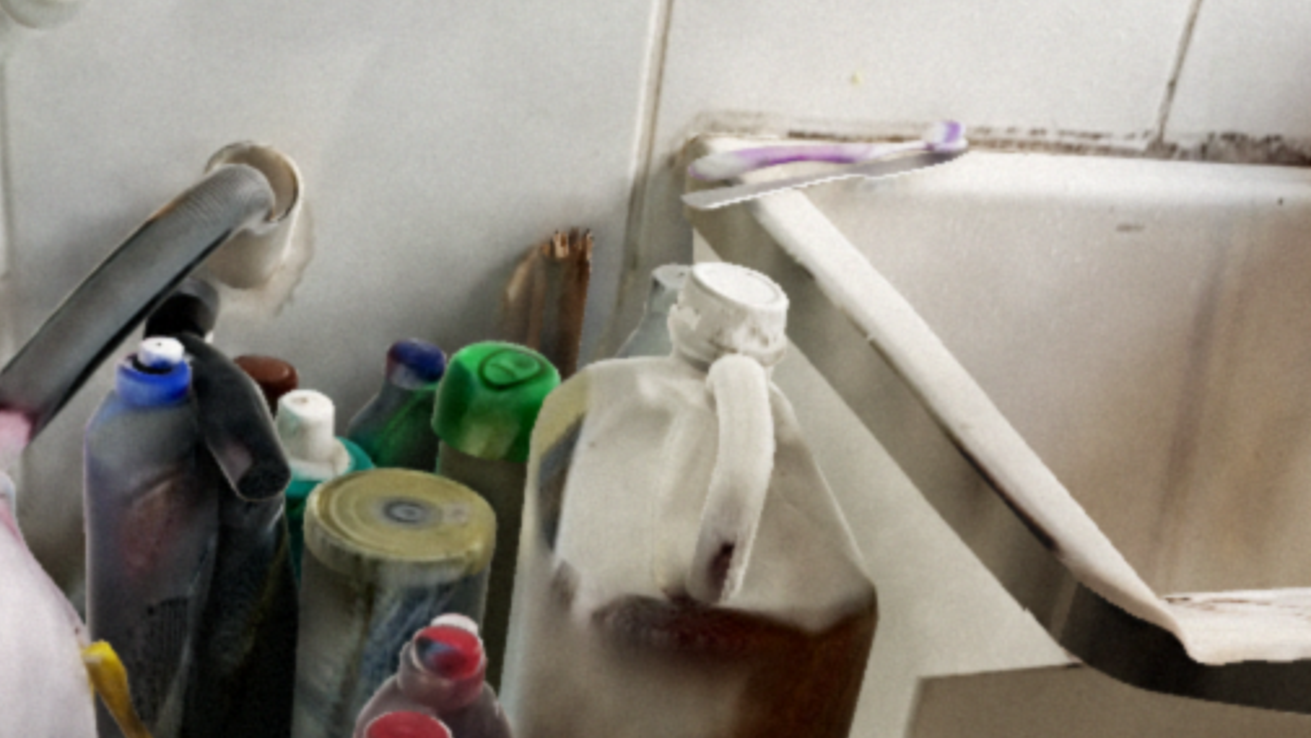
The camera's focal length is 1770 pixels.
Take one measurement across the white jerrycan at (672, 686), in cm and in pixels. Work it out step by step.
Actual size ≈ 15.7 cm
Edge pixels: (503, 666), (856, 709)
Size in the image = √((856 − 503)² + (709 − 666)²) = 356 px
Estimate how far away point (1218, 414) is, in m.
1.089
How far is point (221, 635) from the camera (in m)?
0.783
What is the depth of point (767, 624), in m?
0.674
